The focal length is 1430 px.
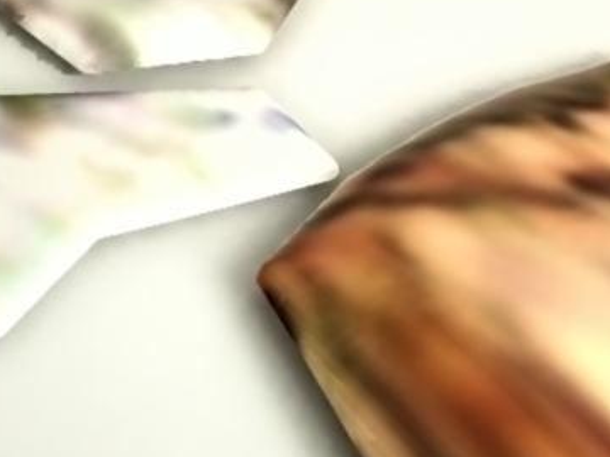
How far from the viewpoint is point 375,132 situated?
32.9cm

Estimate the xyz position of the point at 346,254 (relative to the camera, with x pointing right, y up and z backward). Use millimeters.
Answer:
(8, -5, -281)

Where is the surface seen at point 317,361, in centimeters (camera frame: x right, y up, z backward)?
(0.2, -2.5, -26.8)

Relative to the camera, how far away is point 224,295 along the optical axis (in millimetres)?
288

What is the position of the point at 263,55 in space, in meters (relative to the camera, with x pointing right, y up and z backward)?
(-0.010, 0.042, -0.344)

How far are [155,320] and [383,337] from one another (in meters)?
0.047

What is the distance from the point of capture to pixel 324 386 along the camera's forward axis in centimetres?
26.6

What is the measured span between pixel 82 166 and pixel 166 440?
0.068 m

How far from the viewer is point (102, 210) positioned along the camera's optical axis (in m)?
0.293

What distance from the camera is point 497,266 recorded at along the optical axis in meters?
0.277

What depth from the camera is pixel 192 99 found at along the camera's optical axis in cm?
31.9

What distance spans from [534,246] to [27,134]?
0.358 feet

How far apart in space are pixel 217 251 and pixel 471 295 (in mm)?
56

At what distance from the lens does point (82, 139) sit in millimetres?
306

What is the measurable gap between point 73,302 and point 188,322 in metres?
0.023

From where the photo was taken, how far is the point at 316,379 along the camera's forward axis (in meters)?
0.276

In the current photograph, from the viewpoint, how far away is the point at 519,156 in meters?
0.306

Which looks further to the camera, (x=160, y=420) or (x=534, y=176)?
(x=534, y=176)

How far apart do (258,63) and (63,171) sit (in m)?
0.065
